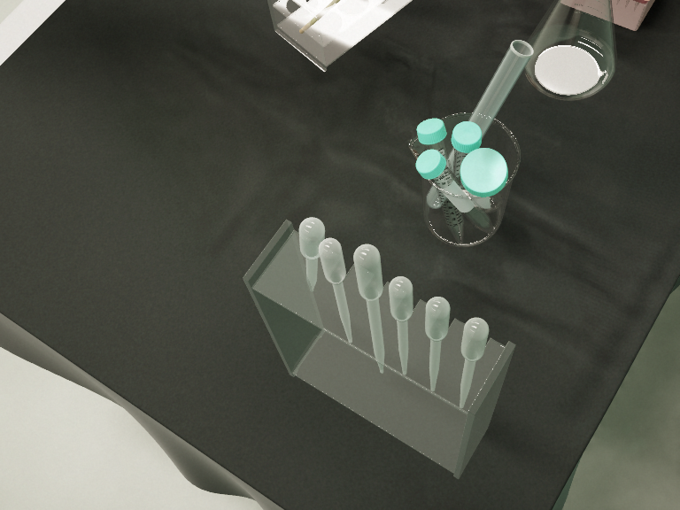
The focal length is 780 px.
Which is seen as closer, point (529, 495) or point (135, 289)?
point (529, 495)

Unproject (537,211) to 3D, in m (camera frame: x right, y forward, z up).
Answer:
(0.166, 0.661, 0.037)

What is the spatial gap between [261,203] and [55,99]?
9.60 inches

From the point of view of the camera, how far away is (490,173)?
21.74 inches

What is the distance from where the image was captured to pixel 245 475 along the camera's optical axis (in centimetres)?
58.6

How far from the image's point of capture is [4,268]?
68.3cm

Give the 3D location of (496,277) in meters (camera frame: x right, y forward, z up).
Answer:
(0.127, 0.638, -0.018)

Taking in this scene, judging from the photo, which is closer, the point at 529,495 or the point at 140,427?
the point at 529,495

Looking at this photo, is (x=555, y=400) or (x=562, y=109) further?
(x=562, y=109)

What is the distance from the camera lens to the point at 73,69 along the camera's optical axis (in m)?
0.776

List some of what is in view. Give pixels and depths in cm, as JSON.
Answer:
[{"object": "clear glass test tube", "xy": [493, 92], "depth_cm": 55.5}]

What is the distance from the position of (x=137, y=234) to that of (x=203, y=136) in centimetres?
11.2

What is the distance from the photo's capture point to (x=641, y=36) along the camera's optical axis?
731 mm

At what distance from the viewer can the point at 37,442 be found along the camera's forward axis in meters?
1.388

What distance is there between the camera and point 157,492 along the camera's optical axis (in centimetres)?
133.1

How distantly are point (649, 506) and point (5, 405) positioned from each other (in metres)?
1.124

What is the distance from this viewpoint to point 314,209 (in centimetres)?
68.1

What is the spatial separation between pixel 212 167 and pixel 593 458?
2.928 feet
